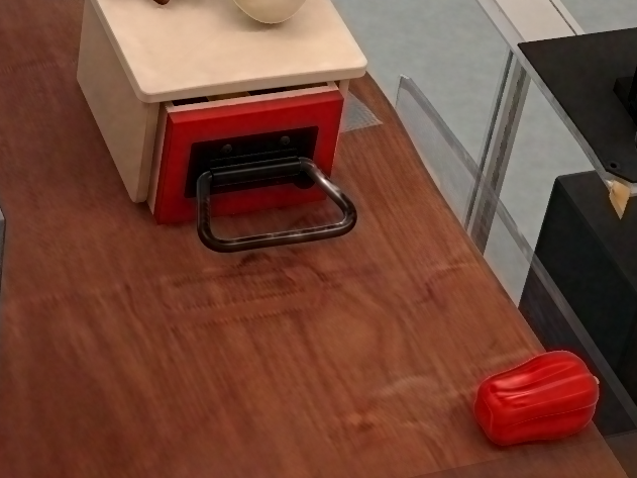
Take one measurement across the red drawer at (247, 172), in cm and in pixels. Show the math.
Real size ≈ 9.5 cm
Edges: (238, 98), (257, 248)
Size in the image = √((257 - 238)² + (248 - 98)²) = 151 px
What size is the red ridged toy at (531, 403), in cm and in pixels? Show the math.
Real size ≈ 7.3 cm
Edges: (481, 426), (595, 376)
Size in the image = √((595 - 481)² + (426 - 376)²) = 124 px
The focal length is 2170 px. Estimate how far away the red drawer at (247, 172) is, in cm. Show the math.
Distance = focal length × real size / size in the image = 2170 × 9.5 / 151 = 136.5 cm
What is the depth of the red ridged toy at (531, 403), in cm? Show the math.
Distance = focal length × real size / size in the image = 2170 × 7.3 / 124 = 127.8 cm
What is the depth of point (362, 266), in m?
1.37
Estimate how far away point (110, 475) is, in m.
1.21
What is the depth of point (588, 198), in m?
1.84
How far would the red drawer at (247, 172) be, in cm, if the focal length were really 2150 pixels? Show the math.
Distance = focal length × real size / size in the image = 2150 × 9.5 / 151 = 135.3 cm
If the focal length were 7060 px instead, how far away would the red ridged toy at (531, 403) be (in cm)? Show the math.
Distance = focal length × real size / size in the image = 7060 × 7.3 / 124 = 415.6 cm
